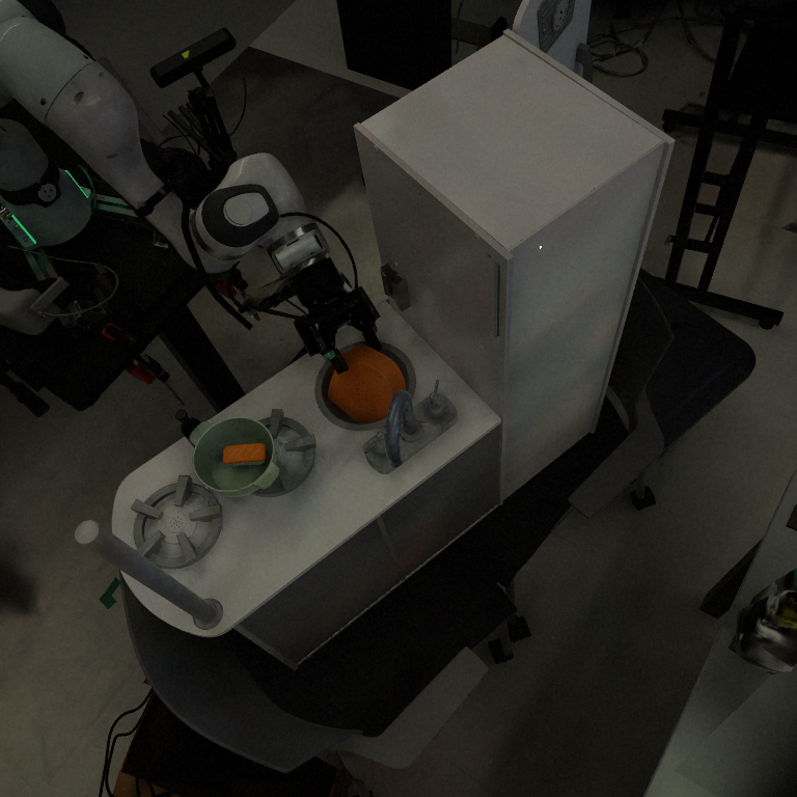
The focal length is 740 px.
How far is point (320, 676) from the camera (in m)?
1.406
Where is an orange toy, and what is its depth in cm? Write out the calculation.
Location: (251, 457)
Edge pixels: (223, 455), (265, 453)
Apparent size = sqrt((265 - 223)^2 + (455 - 453)^2) = 42 px
True size ≈ 6.2 cm
Depth = focal length * true size / apparent size = 740 * 6.2 / 42 = 109.2 cm
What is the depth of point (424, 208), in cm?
89.6
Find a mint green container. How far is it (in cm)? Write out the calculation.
Location: (250, 479)
Edge pixels: (192, 463), (275, 450)
Apparent size = sqrt((275 - 192)^2 + (463 - 450)^2) = 84 px
True size ≈ 12.2 cm
Depth = focal length * true size / apparent size = 740 * 12.2 / 84 = 107.5 cm
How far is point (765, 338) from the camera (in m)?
2.118
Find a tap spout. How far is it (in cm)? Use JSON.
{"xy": [404, 404], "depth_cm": 98.6}
